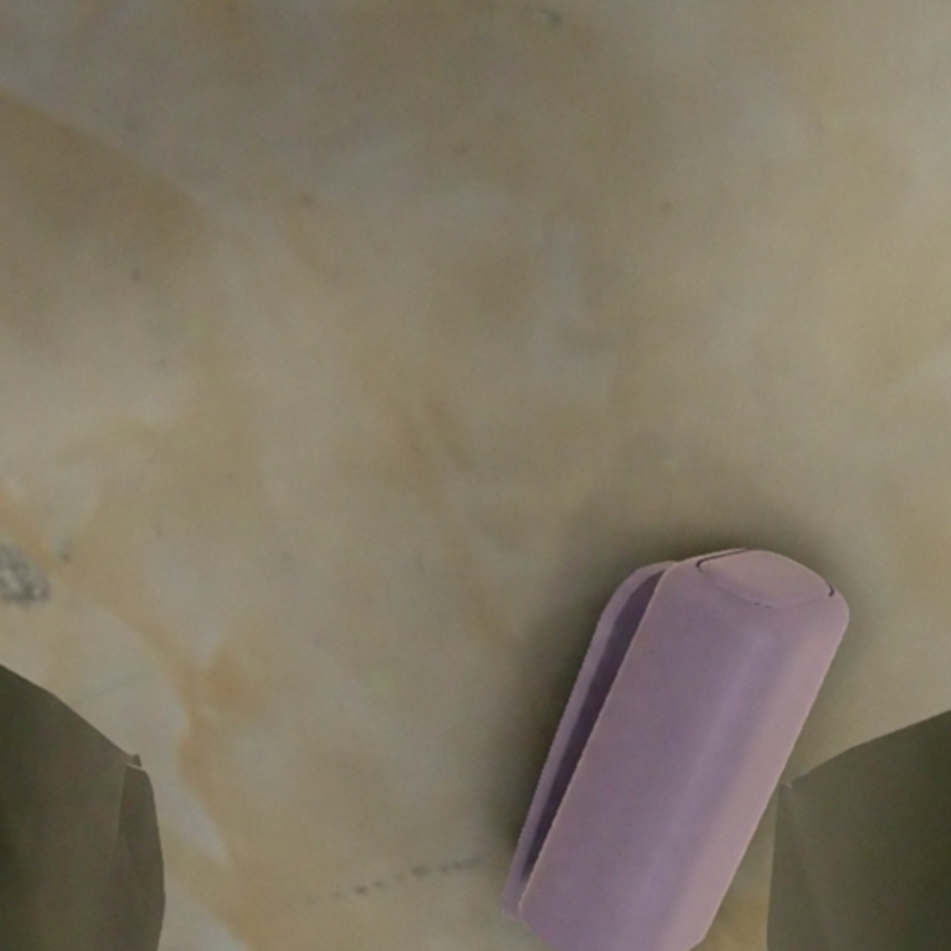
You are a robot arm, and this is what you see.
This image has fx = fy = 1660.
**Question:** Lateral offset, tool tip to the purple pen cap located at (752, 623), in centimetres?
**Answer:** right 3

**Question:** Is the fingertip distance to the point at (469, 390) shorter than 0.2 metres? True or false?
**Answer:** True

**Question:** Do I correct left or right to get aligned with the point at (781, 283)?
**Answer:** right

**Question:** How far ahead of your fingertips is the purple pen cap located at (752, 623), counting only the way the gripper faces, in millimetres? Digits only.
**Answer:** 37

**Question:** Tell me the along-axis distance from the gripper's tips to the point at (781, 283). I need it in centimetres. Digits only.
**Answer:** 6

